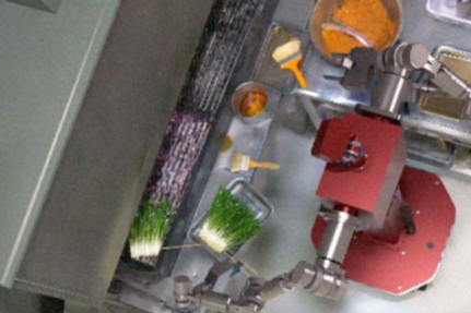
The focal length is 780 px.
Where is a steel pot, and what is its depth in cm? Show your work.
Position in the image: (254, 101)
Opposite edges: (242, 84), (261, 121)
Apparent size = √((261 - 242)² + (121 - 84)²) = 42 px
Actual size ≈ 15.5 cm
Distance = focal length · actual size / apparent size = 780 · 15.5 / 42 = 287.9 cm
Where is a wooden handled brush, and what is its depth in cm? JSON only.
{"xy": [246, 165], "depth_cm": 291.2}
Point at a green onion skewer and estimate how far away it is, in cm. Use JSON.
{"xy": [244, 229], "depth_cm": 283.7}
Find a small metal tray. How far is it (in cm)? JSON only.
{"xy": [277, 83], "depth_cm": 293.6}
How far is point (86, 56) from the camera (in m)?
1.944
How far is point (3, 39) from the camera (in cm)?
201.5
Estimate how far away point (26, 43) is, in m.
1.996
